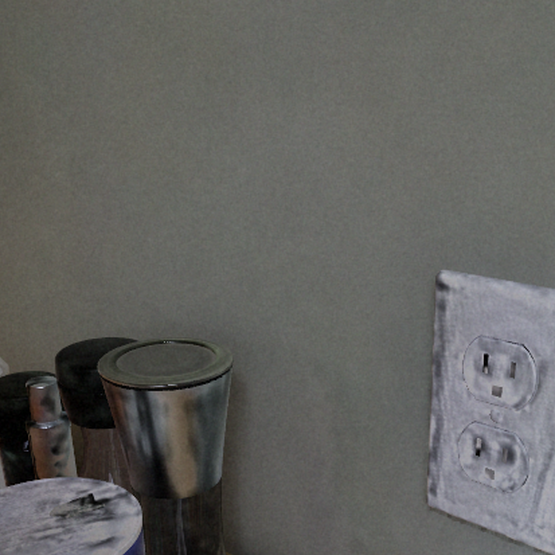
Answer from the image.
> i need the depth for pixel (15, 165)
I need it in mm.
571 mm
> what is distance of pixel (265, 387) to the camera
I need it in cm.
43.5 cm
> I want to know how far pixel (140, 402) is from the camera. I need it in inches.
14.5 in
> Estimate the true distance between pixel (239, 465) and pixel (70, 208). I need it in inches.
7.9 in
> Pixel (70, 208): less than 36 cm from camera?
nope
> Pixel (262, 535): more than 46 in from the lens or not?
nope
